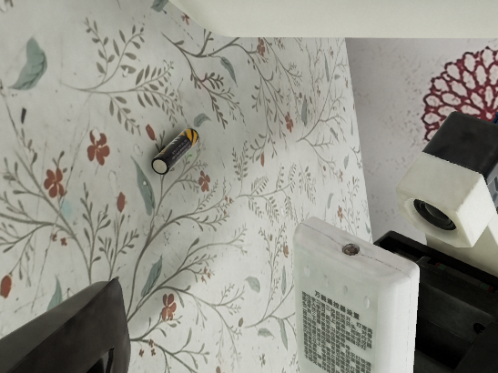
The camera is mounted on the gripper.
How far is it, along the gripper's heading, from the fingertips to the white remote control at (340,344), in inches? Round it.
3 inches.
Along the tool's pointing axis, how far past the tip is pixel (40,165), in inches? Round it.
6 inches.
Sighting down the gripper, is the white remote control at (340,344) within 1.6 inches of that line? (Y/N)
N.
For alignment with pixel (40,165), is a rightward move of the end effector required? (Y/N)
N.
